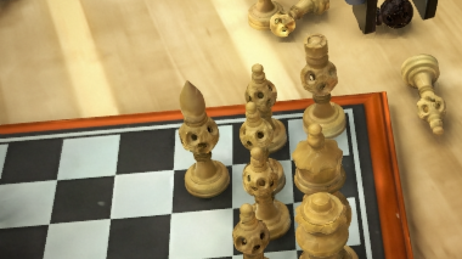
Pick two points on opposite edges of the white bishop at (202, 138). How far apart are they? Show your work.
Real size ~ 2.5 cm
Endpoints: (181, 141), (220, 136)
Size in pixels = sqrt((220 - 181)**2 + (141 - 136)**2) = 39 px
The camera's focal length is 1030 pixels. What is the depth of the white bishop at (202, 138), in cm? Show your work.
Depth = focal length * real size / size in pixels = 1030 * 2.5 / 39 = 66.0 cm
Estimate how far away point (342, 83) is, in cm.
78.3
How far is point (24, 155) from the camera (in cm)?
71.6
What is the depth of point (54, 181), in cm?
69.4
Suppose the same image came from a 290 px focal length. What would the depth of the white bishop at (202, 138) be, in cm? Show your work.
Depth = focal length * real size / size in pixels = 290 * 2.5 / 39 = 18.6 cm
